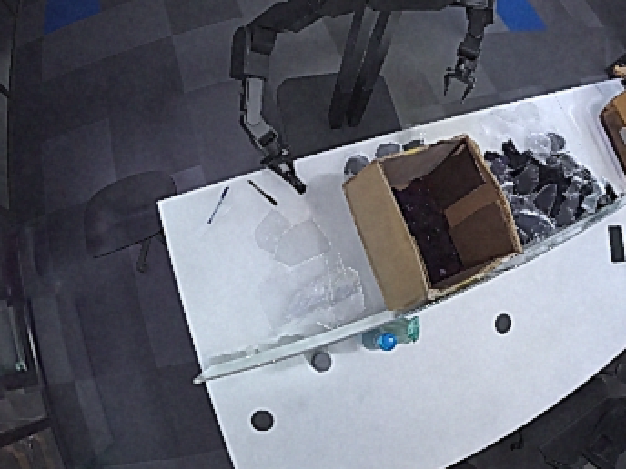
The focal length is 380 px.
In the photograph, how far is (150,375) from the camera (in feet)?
5.801

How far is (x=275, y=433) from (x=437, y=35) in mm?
2611

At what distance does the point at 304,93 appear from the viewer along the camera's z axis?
1.890 meters

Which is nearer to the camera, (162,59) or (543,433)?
(543,433)

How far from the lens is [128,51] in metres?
2.132

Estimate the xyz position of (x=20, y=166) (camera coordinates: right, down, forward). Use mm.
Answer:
(-1862, -421, 1904)

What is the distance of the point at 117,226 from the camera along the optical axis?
142.7 centimetres

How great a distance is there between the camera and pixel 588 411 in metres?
1.459

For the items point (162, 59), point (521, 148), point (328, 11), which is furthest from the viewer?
point (162, 59)

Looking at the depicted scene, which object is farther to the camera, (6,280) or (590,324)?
(6,280)

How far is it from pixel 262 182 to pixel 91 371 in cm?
145.8

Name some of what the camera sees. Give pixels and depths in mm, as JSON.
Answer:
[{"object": "empty bag", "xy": [339, 302], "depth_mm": 1094}, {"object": "swivel chair", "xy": [137, 220], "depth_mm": 1442}, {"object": "glass divider", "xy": [226, 373], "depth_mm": 827}, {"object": "brown cardboard packing box", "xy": [464, 206], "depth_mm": 1160}]

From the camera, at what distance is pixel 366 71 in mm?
1436

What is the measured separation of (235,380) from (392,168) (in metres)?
0.805

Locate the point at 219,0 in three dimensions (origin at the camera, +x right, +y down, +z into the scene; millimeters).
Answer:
(-620, -1653, 2276)

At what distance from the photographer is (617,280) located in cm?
132.9

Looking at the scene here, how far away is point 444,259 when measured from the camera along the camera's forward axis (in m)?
1.237

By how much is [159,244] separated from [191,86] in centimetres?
99.1
